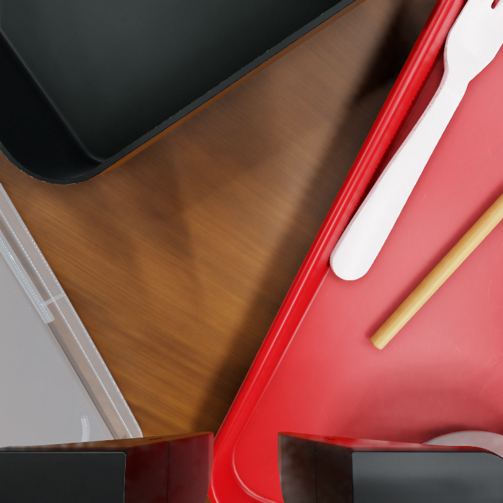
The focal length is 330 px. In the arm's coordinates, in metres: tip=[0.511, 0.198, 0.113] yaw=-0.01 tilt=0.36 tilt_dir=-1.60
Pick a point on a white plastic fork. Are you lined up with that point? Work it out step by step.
White plastic fork: pixel (399, 177)
Going straight down, the gripper lands at: (248, 345)
Error right in the image ≈ 0.072 m
Error up in the image ≈ 0.095 m
Image right, in the arm's axes = (cos(yaw), sin(yaw)) = (cos(-0.01), sin(-0.01)) = (1.000, -0.010)
Image up, in the arm's axes = (-sin(yaw), cos(yaw)) = (0.010, 1.000)
Move = error right × image right + error up × image up = 0.072 × (1.000, -0.010) + 0.095 × (0.010, 1.000) = (0.073, 0.094) m
Goal = tip + move = (0.511, 0.198) + (0.073, 0.094) = (0.584, 0.292) m
Length of the move = √(0.073² + 0.094²) = 0.119 m
Lined up (within 0.02 m)? 0.119 ≥ 0.02, so no
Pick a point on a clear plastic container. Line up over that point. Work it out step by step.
Clear plastic container: pixel (67, 330)
Going straight down, the gripper lands at: (248, 345)
Error right in the image ≈ -0.101 m
Error up in the image ≈ 0.012 m
Image right, in the arm's axes = (cos(yaw), sin(yaw)) = (cos(-0.01), sin(-0.01)) = (1.000, -0.010)
Image up, in the arm's axes = (-sin(yaw), cos(yaw)) = (0.010, 1.000)
Move = error right × image right + error up × image up = -0.101 × (1.000, -0.010) + 0.012 × (0.010, 1.000) = (-0.101, 0.013) m
Goal = tip + move = (0.511, 0.198) + (-0.101, 0.013) = (0.410, 0.211) m
Length of the move = √((-0.101)² + 0.013²) = 0.102 m
Already lined up (within 0.02 m)? 0.102 ≥ 0.02, so no
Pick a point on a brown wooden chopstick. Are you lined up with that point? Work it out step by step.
Brown wooden chopstick: pixel (447, 265)
Going straight down, the gripper lands at: (248, 345)
Error right in the image ≈ 0.101 m
Error up in the image ≈ 0.051 m
Image right, in the arm's axes = (cos(yaw), sin(yaw)) = (cos(-0.01), sin(-0.01)) = (1.000, -0.010)
Image up, in the arm's axes = (-sin(yaw), cos(yaw)) = (0.010, 1.000)
Move = error right × image right + error up × image up = 0.101 × (1.000, -0.010) + 0.051 × (0.010, 1.000) = (0.102, 0.050) m
Goal = tip + move = (0.511, 0.198) + (0.102, 0.050) = (0.613, 0.248) m
Length of the move = √(0.102² + 0.050²) = 0.114 m
Lined up (within 0.02 m)? 0.114 ≥ 0.02, so no
